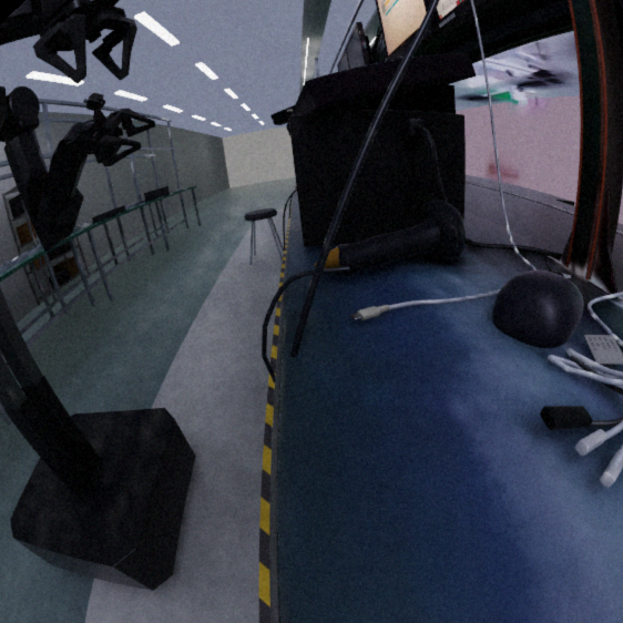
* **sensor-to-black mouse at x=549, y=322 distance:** 0.183 metres
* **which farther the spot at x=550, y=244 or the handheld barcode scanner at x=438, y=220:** The spot at x=550, y=244
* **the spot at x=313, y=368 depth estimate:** 0.205 metres
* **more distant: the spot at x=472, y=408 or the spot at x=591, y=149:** The spot at x=591, y=149
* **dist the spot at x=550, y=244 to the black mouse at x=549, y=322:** 0.352 metres
